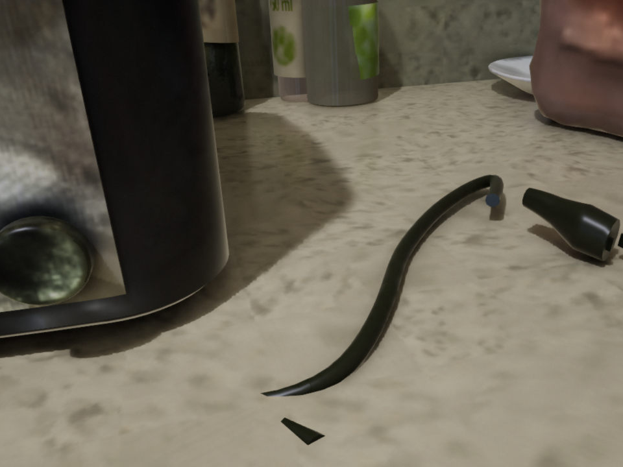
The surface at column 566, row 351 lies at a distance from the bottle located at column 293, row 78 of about 43.8 cm.
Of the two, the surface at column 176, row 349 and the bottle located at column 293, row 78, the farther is the bottle located at column 293, row 78.
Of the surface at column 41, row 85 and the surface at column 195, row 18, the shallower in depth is the surface at column 41, row 85.
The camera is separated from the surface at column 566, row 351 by 18.2 cm.
